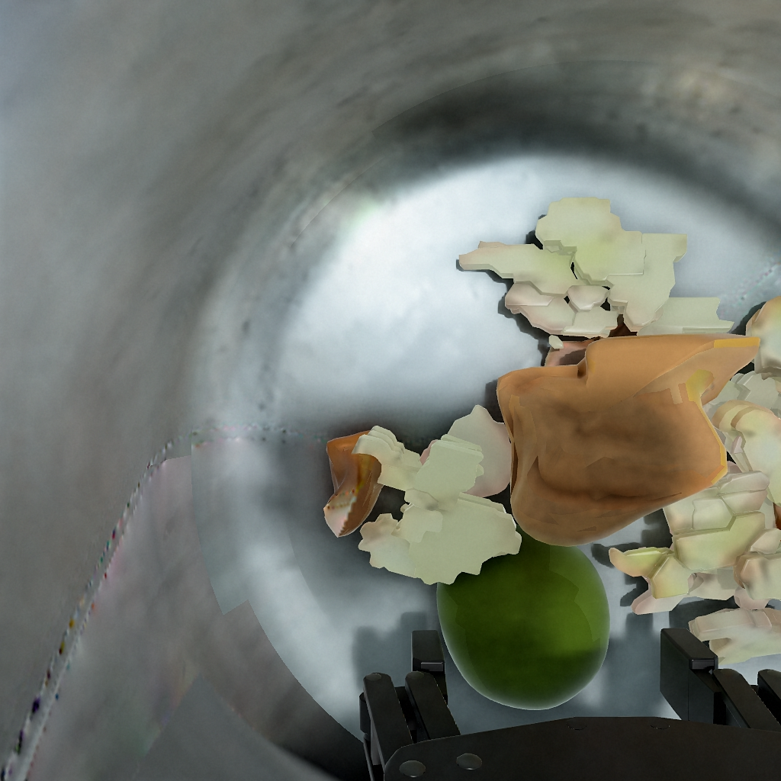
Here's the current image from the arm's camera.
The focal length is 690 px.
From the viewpoint of this photo, the orange-brown food scrap @ <348, 486> is 192 mm away.
Distance from the claw tips to the spot at <393, 204> is estimated at 137 mm.
With respect to the gripper tips, the lateral displacement of the orange-brown food scrap @ <348, 486> is 55 mm left.
Projected onto the approach axis, the distance from the fingertips to the spot at <240, 590> comes to 24 mm.
Along the tool axis, the spot at <451, 191> sits beyond the tool tip by 20 mm.
The lateral correction needed for the spot at <451, 191> is to the left.
In the plane perpendicular to the gripper's axis, the tool must move to align with the spot at <240, 590> by 90 mm left and 12 mm up.
